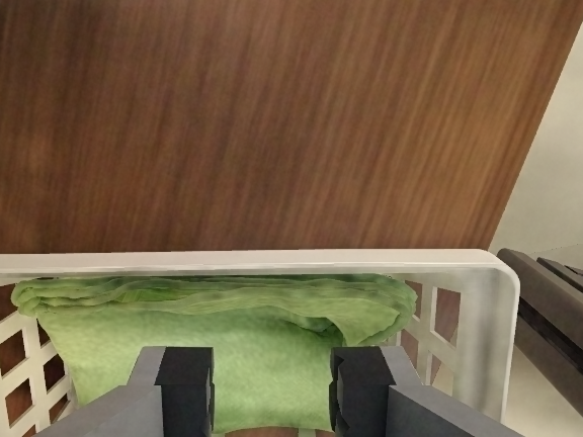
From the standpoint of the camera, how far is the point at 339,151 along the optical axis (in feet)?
0.587

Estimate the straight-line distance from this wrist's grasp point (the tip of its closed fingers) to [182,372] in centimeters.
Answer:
2.4

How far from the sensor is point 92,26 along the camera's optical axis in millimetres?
163

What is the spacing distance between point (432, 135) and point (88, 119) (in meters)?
0.109

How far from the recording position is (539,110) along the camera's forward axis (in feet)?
0.590

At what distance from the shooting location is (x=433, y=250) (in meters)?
0.128

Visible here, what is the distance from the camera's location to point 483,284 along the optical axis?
134 mm

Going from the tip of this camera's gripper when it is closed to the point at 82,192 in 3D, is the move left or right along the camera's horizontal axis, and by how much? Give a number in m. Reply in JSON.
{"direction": "left", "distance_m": 0.064}

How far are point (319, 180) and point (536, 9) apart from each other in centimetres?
8.3

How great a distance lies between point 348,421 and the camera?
0.335 ft

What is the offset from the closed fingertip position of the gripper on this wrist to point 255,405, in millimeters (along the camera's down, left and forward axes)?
(31, 8, 69)

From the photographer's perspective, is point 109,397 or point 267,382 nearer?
point 109,397

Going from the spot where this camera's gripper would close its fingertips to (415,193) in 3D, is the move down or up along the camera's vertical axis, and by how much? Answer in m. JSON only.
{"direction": "up", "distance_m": 0.042}

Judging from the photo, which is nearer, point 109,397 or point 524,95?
point 109,397

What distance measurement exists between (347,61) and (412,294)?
76 millimetres

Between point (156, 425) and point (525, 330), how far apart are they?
0.238 metres

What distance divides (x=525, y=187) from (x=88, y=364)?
25.6cm

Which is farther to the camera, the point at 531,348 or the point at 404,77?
the point at 531,348

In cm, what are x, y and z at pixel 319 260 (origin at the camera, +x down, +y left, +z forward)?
(0.9, -0.6, 12.0)

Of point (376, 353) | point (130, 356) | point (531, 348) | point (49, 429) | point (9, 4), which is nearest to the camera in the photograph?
point (49, 429)

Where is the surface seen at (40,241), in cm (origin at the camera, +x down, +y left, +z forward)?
(0.8, 8.4, 18.0)

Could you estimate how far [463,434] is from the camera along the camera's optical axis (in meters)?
0.087

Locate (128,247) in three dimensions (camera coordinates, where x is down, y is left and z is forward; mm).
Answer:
(10, 55, 182)

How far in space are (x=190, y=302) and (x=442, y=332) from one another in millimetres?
106

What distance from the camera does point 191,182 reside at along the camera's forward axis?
0.584 feet

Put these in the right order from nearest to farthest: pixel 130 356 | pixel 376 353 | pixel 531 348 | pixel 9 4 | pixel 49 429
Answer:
pixel 49 429 < pixel 376 353 < pixel 9 4 < pixel 130 356 < pixel 531 348

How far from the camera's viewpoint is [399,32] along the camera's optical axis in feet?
0.559
